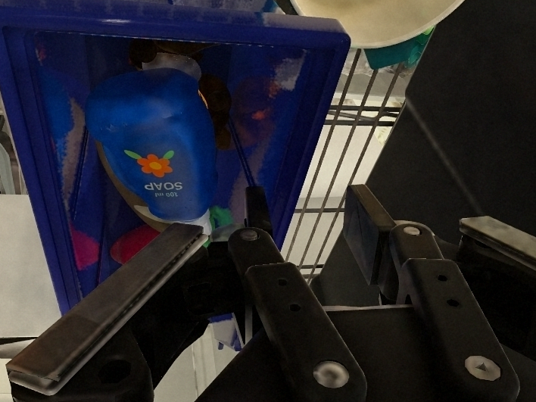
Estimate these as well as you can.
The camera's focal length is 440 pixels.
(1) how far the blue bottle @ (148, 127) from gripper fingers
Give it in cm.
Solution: 11.5
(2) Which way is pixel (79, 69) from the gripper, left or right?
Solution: left
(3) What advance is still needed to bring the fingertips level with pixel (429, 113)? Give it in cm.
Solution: 16.0
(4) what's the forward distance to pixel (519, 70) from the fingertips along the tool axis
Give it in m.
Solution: 0.092
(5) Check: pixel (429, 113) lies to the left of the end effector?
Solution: no
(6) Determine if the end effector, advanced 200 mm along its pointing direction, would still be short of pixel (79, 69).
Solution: no
